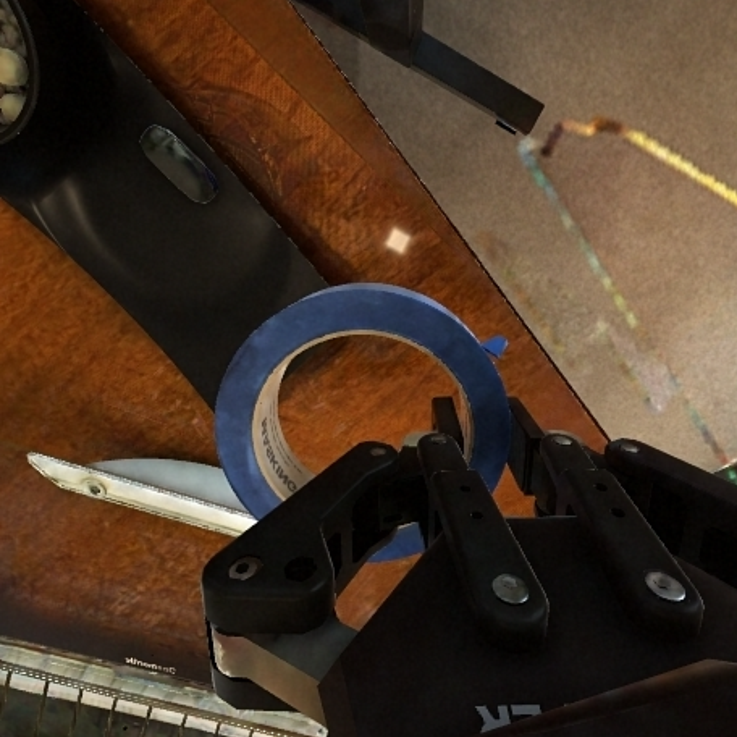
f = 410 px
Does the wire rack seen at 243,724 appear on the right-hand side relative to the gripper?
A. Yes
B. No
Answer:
B. No
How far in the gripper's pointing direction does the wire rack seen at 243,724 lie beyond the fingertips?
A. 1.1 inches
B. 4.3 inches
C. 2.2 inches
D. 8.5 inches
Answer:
A. 1.1 inches
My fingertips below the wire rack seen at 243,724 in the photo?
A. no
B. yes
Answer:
A. no
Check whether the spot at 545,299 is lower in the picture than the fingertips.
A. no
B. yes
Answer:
A. no
